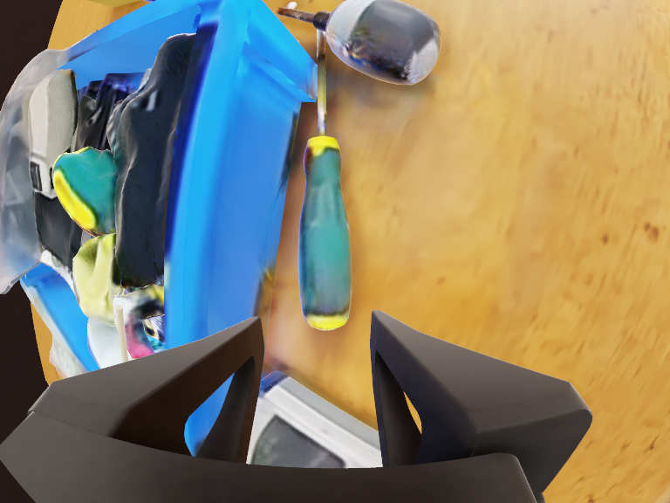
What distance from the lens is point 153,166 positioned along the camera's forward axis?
0.356ft

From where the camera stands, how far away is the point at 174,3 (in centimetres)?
9.3

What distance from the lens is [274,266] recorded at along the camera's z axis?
19.0cm

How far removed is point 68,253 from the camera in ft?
0.660

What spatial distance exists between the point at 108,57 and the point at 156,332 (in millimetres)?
185

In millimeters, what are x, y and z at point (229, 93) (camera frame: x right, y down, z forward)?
(-35, -52, 99)

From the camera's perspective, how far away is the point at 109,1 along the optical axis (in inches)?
9.05

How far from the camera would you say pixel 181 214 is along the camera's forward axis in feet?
0.328

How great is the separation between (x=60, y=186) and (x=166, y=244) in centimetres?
6.5

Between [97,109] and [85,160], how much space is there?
95 mm

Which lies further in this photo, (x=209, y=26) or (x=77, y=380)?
(x=209, y=26)

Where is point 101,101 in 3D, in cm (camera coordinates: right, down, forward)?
(-15.4, -9.9, 16.9)

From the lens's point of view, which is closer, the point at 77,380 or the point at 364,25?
the point at 77,380

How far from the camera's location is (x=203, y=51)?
8.8 cm

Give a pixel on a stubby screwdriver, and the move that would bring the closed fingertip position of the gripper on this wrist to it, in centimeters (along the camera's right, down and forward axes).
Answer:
(393, 40), offset (2.8, -10.6, -0.4)

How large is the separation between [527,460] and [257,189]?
0.145m

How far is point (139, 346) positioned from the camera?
114 mm

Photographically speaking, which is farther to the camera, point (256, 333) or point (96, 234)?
point (96, 234)
